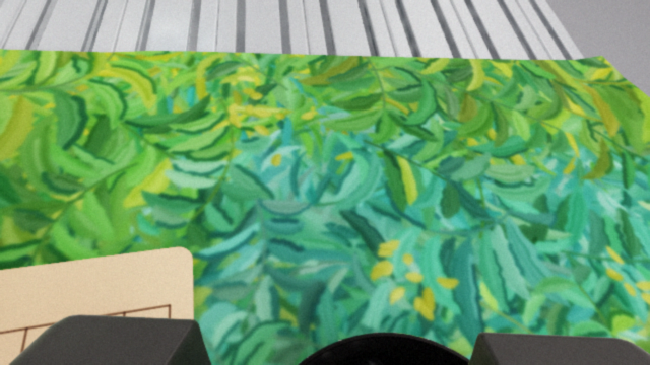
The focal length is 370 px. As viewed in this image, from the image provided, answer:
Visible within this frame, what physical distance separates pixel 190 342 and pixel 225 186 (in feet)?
0.67

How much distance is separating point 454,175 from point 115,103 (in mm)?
254

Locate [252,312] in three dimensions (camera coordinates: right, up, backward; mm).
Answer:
(-41, -73, -204)

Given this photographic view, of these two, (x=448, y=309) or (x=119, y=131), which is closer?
(x=448, y=309)

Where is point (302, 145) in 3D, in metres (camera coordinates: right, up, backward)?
(-0.017, 0.027, -0.268)

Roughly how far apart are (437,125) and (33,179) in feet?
0.93

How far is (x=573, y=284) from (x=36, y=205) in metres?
0.34

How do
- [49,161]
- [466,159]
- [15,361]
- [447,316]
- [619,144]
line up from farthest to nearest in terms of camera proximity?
[619,144] → [466,159] → [49,161] → [447,316] → [15,361]

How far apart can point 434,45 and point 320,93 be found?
0.13m

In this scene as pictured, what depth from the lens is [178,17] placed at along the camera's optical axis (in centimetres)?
32.5

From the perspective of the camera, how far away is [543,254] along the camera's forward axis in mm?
245

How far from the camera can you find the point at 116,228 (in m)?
0.22

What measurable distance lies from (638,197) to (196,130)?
1.101 feet

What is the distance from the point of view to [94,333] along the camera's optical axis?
0.05 m

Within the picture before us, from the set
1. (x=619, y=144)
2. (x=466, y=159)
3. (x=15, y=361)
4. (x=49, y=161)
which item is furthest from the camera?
(x=619, y=144)

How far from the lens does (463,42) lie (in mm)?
357

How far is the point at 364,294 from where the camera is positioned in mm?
217

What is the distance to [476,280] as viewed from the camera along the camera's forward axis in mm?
230

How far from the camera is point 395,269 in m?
0.23

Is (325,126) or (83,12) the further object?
(83,12)

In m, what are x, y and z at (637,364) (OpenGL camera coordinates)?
(0.035, -0.020, -0.041)

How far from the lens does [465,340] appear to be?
0.690 feet

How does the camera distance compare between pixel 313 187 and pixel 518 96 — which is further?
pixel 518 96
